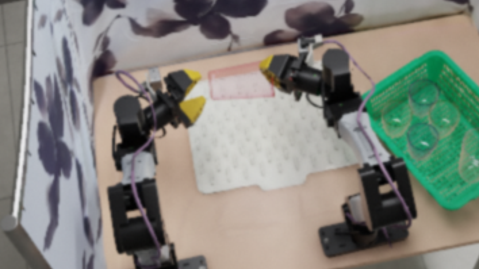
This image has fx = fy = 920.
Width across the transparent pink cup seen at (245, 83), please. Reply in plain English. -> I'd estimate 0.07 m.
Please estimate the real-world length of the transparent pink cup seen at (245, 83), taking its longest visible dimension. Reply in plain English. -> 0.14 m, roughly.
